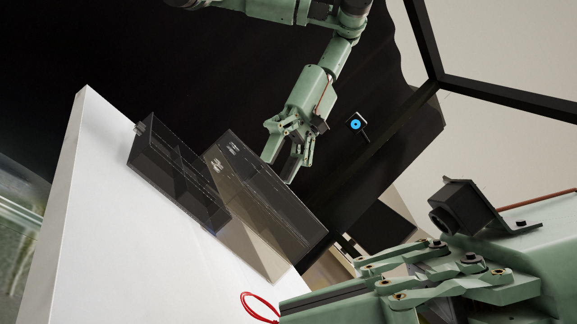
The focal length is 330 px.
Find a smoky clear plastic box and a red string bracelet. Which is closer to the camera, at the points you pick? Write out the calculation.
Smoky clear plastic box: pixel (261, 233), depth ~ 39.9 cm
Red string bracelet: pixel (255, 314), depth ~ 18.7 cm
Compare the depths: 18.7 < 39.9
Closer: red string bracelet
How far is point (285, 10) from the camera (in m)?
0.630
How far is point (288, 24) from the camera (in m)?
0.658
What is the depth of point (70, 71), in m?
1.190
